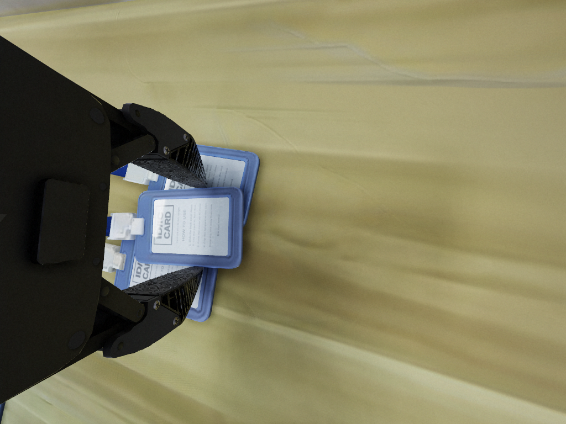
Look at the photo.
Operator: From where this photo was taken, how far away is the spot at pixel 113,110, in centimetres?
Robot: 9.3 centimetres
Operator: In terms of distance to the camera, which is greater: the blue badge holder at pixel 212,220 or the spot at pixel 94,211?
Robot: The blue badge holder at pixel 212,220
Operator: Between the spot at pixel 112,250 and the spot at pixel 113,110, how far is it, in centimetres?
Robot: 17.5 centimetres
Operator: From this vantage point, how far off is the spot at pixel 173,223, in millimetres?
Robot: 194 millimetres
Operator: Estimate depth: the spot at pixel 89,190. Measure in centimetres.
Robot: 6.5 centimetres
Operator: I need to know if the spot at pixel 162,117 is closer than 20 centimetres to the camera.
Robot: Yes
